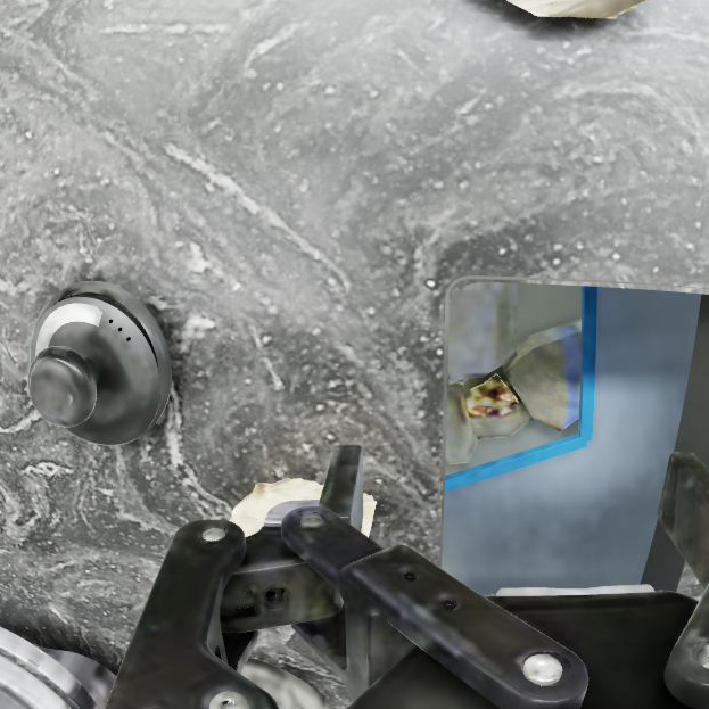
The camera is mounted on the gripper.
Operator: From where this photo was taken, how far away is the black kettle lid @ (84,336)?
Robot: 25.0cm
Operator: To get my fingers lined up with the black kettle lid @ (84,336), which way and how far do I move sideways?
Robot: 18.1cm left
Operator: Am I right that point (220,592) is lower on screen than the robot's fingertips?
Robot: yes
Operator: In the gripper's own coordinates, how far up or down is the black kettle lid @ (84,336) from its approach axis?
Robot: 1.9cm up
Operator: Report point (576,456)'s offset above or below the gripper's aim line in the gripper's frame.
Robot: 16.6cm down
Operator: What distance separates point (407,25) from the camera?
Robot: 20.5cm
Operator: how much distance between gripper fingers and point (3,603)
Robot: 39.2cm
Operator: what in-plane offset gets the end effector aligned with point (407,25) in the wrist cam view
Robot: 3.3cm left / 14.7cm up
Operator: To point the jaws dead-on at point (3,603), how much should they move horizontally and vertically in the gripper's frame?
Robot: 32.5cm left / 18.2cm down
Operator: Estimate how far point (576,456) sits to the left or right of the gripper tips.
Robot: 13.1cm right
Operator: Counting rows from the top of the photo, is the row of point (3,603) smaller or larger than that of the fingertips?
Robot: larger
